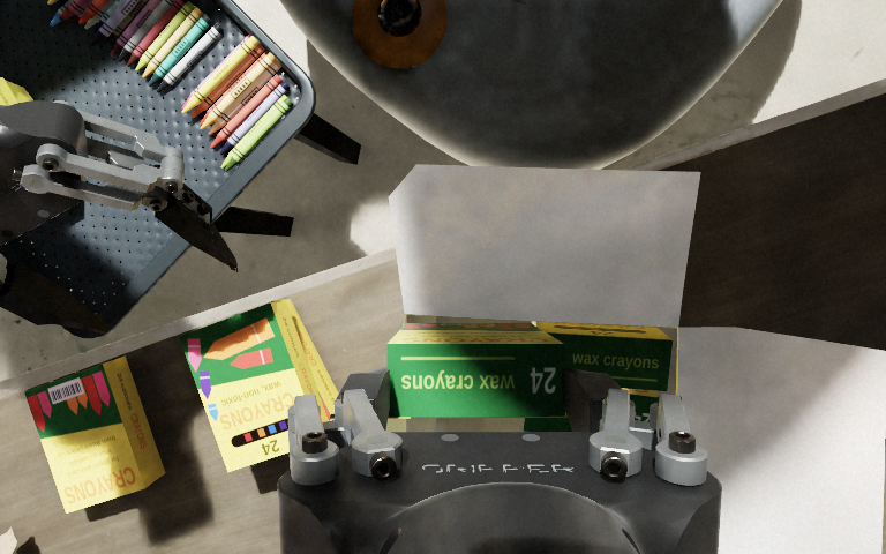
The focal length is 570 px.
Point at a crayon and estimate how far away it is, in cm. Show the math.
Position in the image: (187, 43)
Edge pixels: (149, 86), (208, 17)
Size in the image = sqrt((208 - 149)^2 + (86 - 17)^2) = 91 px
Real size ≈ 8.0 cm
Distance from the camera = focal length * real size / size in the image = 570 * 8.0 / 91 = 50.1 cm
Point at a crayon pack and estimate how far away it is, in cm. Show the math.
Position in the image: (458, 369)
Edge pixels: (389, 371), (561, 369)
Size in the image = sqrt((561 - 389)^2 + (371 - 369)^2) = 172 px
Real size ≈ 6.6 cm
Distance from the camera = focal length * real size / size in the image = 570 * 6.6 / 172 = 21.9 cm
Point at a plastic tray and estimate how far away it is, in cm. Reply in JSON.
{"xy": [308, 98], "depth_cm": 47.7}
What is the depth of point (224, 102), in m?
0.484
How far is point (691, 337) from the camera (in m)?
0.282
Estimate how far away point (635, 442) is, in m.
0.122
